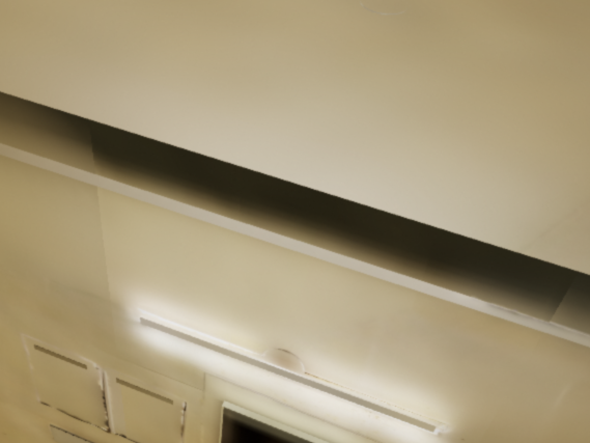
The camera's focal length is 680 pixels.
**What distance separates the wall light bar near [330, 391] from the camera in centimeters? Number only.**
128

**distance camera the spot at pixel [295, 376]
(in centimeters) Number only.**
129

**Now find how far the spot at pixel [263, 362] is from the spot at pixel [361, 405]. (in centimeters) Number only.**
20

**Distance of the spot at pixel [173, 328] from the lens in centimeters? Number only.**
133

